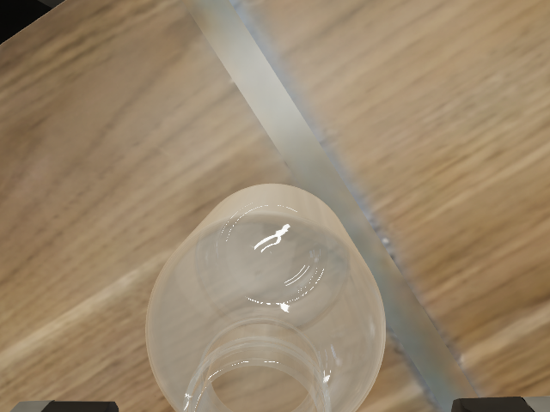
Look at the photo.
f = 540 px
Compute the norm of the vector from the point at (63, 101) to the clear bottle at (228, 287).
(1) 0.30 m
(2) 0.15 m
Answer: 2
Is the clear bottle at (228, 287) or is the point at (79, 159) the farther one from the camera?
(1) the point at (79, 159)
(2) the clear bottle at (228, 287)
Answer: 1
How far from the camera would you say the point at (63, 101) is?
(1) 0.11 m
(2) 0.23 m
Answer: 2
